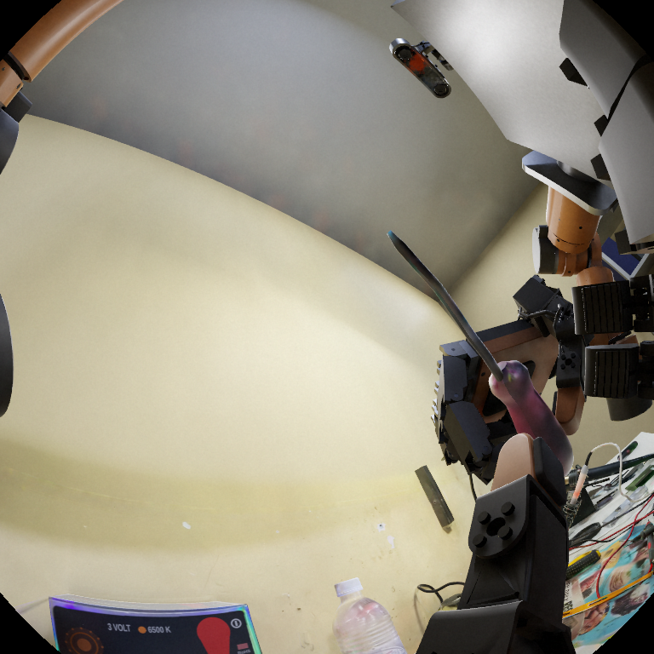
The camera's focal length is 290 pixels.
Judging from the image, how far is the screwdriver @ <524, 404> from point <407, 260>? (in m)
~0.111 m

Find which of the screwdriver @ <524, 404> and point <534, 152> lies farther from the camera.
Point <534, 152>

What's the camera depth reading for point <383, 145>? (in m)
~1.506 m

